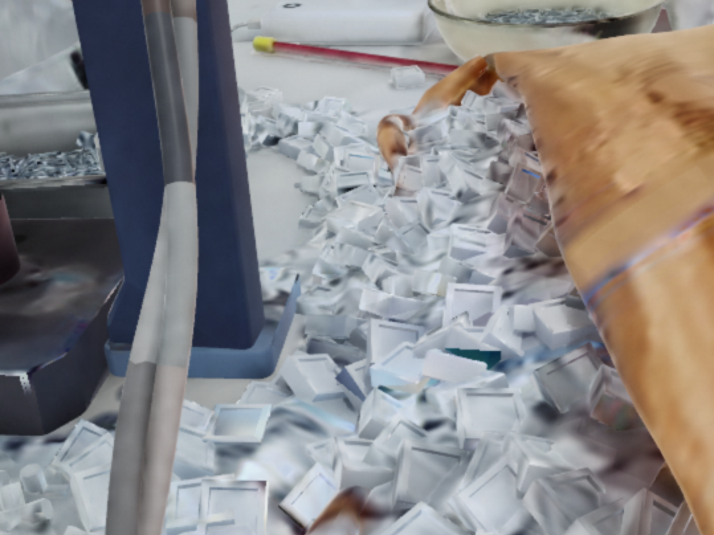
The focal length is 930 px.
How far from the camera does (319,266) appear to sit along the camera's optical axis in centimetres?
41.9

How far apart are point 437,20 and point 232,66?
15.70 inches

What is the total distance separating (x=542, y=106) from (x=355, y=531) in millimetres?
244

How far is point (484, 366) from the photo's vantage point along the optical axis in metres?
0.302

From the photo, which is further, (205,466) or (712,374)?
(205,466)

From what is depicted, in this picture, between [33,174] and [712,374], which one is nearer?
[712,374]

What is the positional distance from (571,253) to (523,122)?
18.4 centimetres

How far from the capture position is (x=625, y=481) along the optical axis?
0.785 feet

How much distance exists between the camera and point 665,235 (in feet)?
0.916

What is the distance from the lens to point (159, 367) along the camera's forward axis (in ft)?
0.566

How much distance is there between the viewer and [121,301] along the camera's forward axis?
357 mm

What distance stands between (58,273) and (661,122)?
25.1 cm

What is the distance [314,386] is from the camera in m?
0.331

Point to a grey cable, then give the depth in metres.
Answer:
(156, 330), 0.175 metres

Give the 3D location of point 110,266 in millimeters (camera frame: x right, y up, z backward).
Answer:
(-104, 0, -394)

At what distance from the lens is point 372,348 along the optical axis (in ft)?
1.084

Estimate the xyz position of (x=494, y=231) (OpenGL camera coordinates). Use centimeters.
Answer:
(5.7, 1.5, -38.7)

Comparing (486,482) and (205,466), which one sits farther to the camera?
(205,466)
